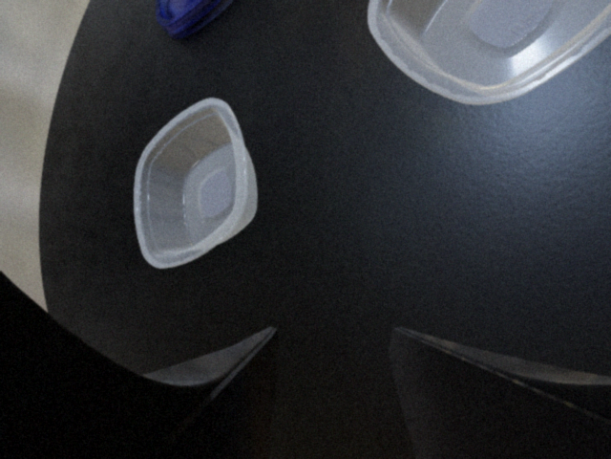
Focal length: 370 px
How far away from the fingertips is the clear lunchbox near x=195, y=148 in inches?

16.1

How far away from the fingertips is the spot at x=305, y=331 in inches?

9.7

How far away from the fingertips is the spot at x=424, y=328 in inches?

8.0

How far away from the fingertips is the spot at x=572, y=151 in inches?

9.8

